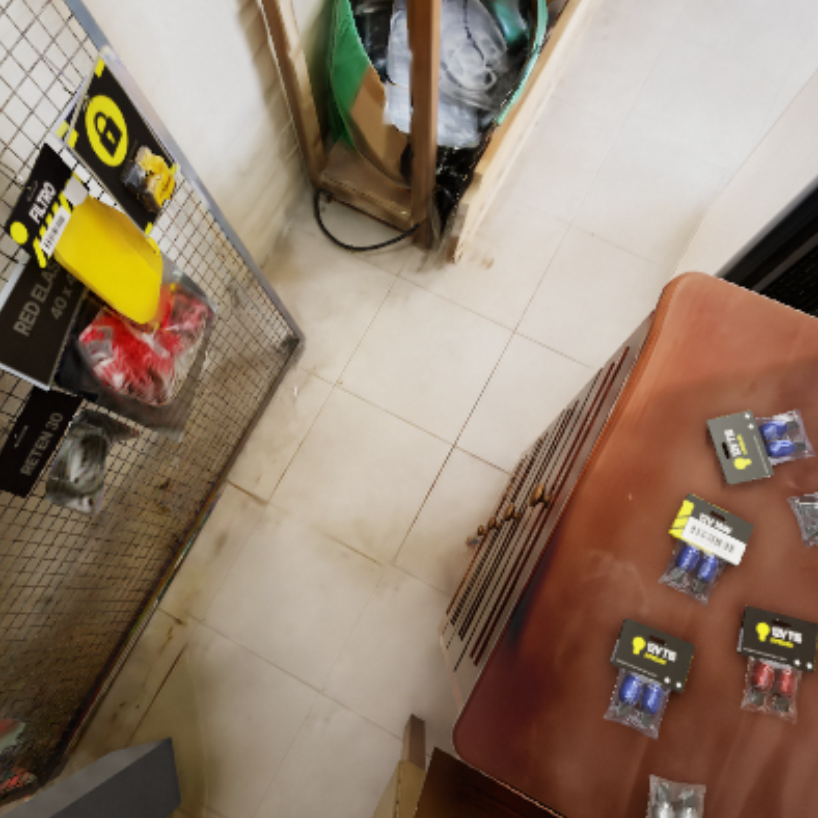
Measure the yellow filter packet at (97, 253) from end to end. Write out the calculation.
True span ~ 23.1 cm
Edge pixels: (23, 186), (157, 307)
Span in pixels = sqrt((157 - 23)**2 + (307 - 186)**2) = 181 px
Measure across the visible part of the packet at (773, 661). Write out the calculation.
True span ~ 7.8 cm
Edge pixels: (761, 711), (785, 615)
Span in pixels = sqrt((785 - 761)**2 + (711 - 615)**2) = 99 px
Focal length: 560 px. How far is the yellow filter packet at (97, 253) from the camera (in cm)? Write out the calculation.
Distance = focal length * true span / span in pixels = 560 * 23.1 / 181 = 71.5 cm
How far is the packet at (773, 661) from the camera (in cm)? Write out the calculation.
Distance = focal length * true span / span in pixels = 560 * 7.8 / 99 = 44.1 cm
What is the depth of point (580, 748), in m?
0.443
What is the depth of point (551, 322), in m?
1.414
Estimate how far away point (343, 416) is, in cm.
138.4
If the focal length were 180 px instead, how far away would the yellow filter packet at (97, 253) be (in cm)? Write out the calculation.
Distance = focal length * true span / span in pixels = 180 * 23.1 / 181 = 23.0 cm
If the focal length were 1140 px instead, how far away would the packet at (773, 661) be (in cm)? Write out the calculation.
Distance = focal length * true span / span in pixels = 1140 * 7.8 / 99 = 89.8 cm
